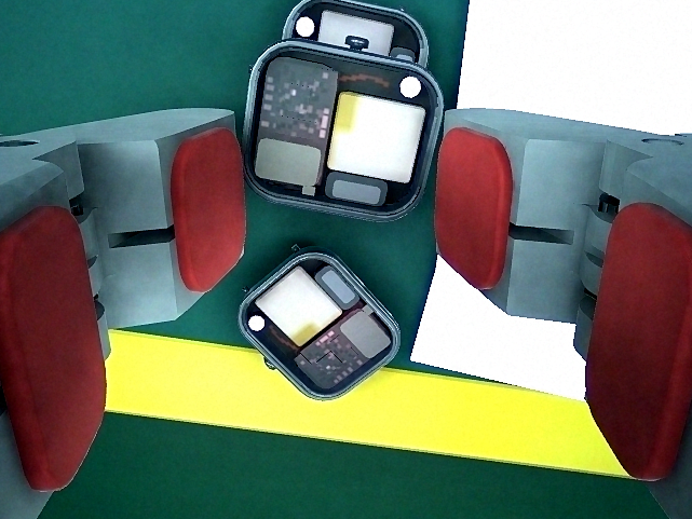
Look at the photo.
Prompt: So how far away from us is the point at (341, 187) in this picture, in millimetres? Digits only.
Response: 141

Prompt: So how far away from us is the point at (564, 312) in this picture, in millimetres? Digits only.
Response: 110

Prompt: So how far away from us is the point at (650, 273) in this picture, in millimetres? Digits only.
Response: 65

